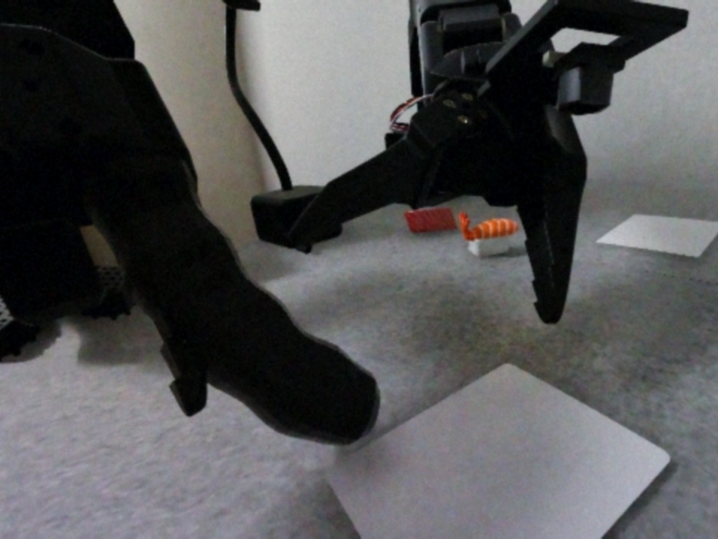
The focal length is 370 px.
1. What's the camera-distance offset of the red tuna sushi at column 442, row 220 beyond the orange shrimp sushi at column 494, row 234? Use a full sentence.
In this image, the red tuna sushi at column 442, row 220 is behind the orange shrimp sushi at column 494, row 234 by roughly 7.2 cm.
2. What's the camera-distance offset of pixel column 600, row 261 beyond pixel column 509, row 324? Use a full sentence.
In this image, pixel column 600, row 261 is behind pixel column 509, row 324 by roughly 5.4 cm.
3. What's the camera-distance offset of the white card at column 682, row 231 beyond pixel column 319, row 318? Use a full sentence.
In this image, the white card at column 682, row 231 is behind pixel column 319, row 318 by roughly 4.2 cm.
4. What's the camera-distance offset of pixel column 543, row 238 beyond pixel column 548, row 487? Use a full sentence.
In this image, pixel column 543, row 238 is behind pixel column 548, row 487 by roughly 3.8 cm.
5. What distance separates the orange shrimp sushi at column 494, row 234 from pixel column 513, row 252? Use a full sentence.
Measured in 3D, the distance from the orange shrimp sushi at column 494, row 234 to pixel column 513, row 252 is 2.6 cm.
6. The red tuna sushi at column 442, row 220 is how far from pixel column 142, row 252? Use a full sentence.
The segment joining pixel column 142, row 252 and the red tuna sushi at column 442, row 220 has a length of 27.5 cm.
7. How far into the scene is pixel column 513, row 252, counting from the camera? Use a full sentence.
Along the camera's viewing axis, pixel column 513, row 252 is 27.4 cm out.
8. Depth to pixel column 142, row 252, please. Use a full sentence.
Along the camera's viewing axis, pixel column 142, row 252 is 9.7 cm out.
